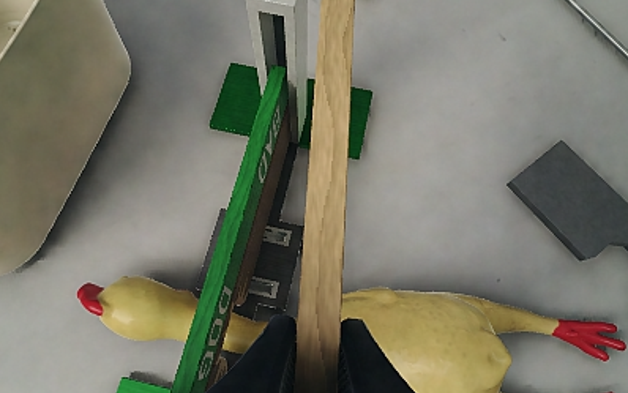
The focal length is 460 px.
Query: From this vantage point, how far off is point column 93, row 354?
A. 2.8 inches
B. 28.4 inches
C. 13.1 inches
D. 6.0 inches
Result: C.
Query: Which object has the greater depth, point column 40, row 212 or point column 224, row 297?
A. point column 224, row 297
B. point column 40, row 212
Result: B.
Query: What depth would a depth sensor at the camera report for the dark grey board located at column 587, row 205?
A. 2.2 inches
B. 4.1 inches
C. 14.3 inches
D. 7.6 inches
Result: C.
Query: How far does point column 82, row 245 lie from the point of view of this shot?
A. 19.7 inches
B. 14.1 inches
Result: B.
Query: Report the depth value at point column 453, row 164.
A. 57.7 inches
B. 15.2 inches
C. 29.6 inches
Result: B.
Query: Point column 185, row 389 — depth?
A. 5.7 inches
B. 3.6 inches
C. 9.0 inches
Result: C.
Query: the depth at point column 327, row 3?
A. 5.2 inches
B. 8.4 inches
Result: A.
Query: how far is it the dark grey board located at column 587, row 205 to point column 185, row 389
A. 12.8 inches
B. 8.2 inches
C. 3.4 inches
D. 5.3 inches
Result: A.
